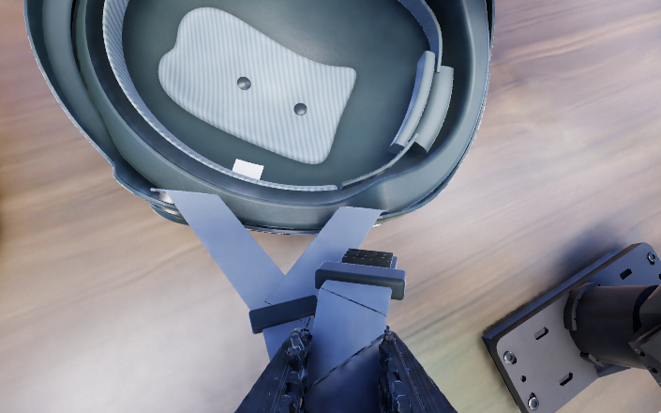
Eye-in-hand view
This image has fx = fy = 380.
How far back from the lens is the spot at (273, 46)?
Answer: 30.3 centimeters
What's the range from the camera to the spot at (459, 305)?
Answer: 33.3 centimeters
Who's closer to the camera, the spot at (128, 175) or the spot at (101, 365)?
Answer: The spot at (128, 175)
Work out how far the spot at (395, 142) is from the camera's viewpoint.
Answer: 21.9 centimeters
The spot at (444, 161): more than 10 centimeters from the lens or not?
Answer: Yes
